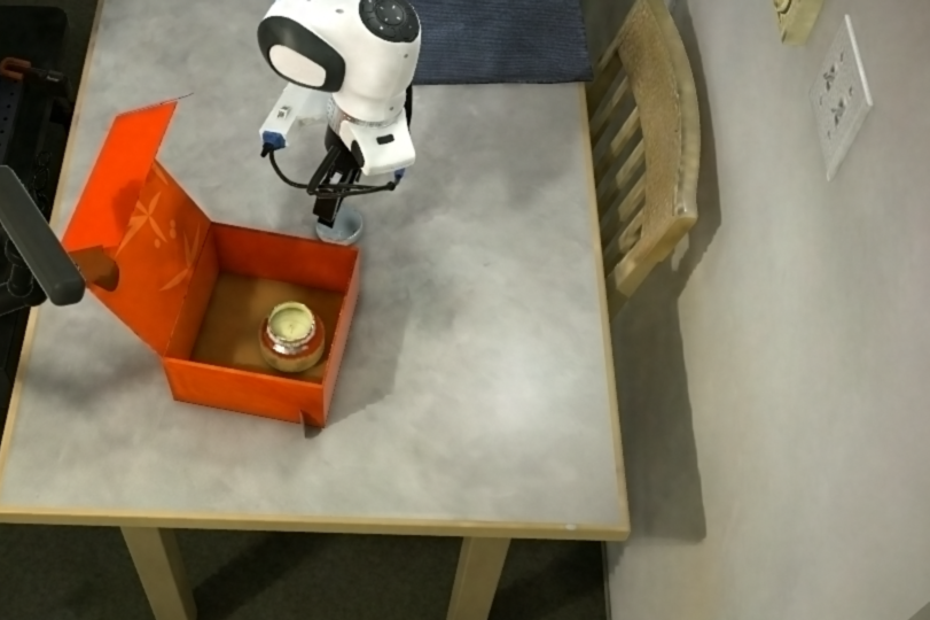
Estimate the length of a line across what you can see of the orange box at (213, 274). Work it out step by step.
Real size ≈ 37.7 cm
Edge pixels: (95, 163), (334, 388)
Size in the image = √((334 - 95)² + (388 - 163)²) = 328 px
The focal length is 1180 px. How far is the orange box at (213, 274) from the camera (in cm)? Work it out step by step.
Distance = focal length × real size / size in the image = 1180 × 37.7 / 328 = 135.6 cm
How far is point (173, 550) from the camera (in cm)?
181.7
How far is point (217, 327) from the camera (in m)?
1.531
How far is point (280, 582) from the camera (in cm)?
213.7
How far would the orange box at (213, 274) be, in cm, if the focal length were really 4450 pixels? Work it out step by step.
Distance = focal length × real size / size in the image = 4450 × 37.7 / 328 = 511.5 cm
